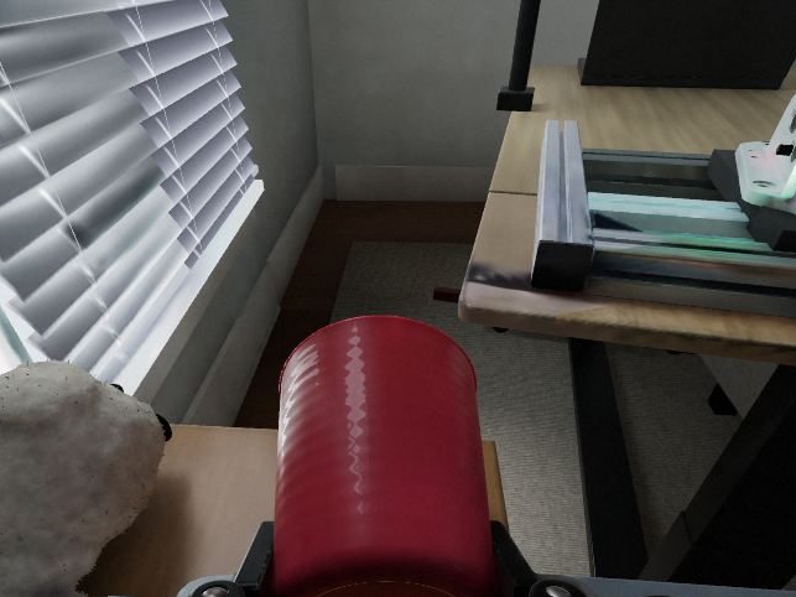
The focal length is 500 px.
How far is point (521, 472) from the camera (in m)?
1.172
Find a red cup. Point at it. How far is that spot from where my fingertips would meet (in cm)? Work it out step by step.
Where the fingertips would meet: pixel (380, 545), depth ≈ 15.5 cm
Red cup: pixel (407, 546), depth ≈ 11.0 cm
Ahead = object depth - fingertip depth = 11.0 - 15.5 = -4.5 cm
Right of the fingertips ≈ 0.5 cm
Down from the fingertips ≈ -1.7 cm
Total distance = sqrt(ahead^2 + right^2 + down^2) = sqrt((-4.5)^2 + 0.5^2 + (-1.7)^2) = 4.8 cm
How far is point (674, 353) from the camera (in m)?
1.476
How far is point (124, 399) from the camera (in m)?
0.182
